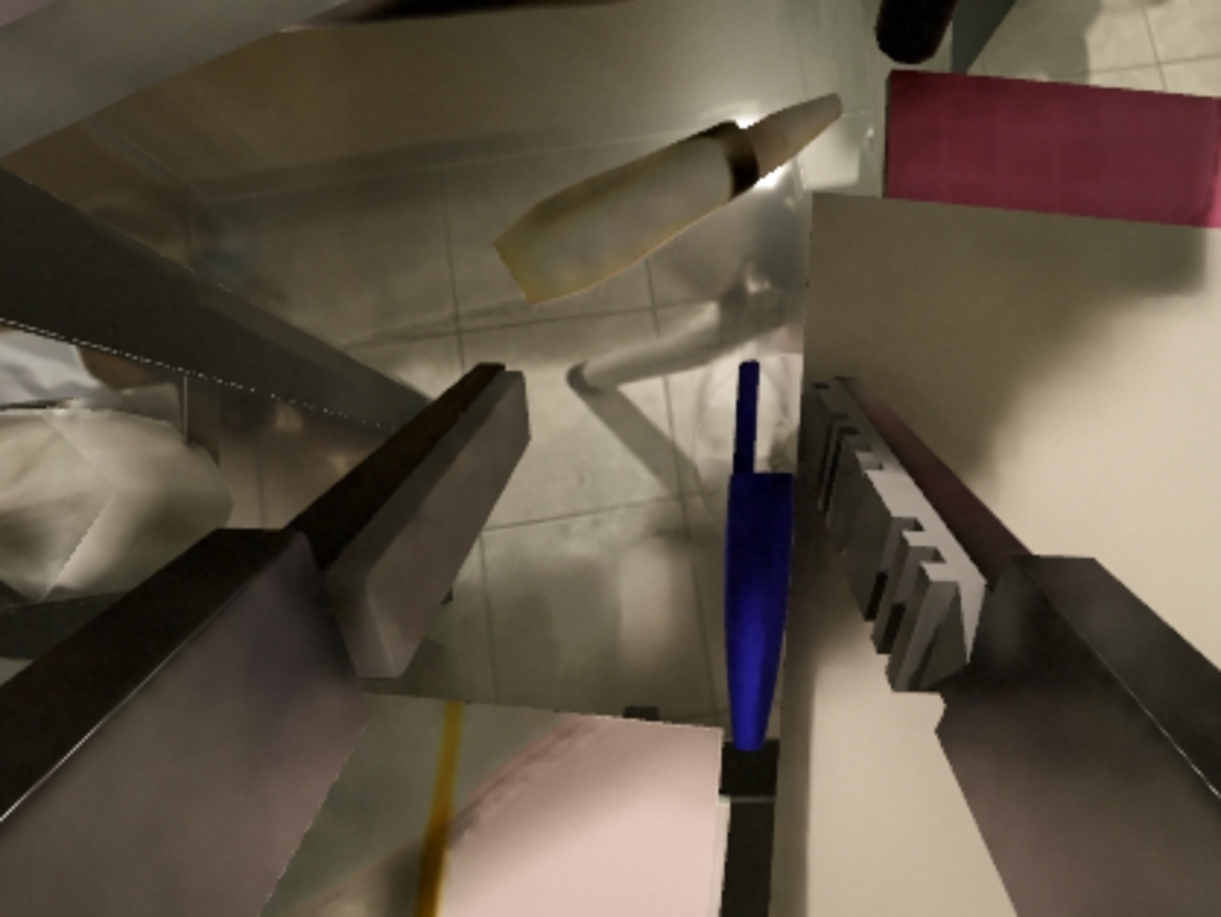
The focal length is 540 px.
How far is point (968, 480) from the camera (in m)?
0.089
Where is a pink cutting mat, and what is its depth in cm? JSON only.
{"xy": [1055, 167], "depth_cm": 9.7}
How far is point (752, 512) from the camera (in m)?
0.081
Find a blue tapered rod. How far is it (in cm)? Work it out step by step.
Position in the image: (746, 556)
Endpoints: (724, 554), (791, 554)
Apparent size = 791 - 724 = 67 px
Real size ≈ 1.0 cm
Distance = focal length · real size / apparent size = 540 · 1.0 / 67 = 8.1 cm
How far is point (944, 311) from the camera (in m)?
0.092
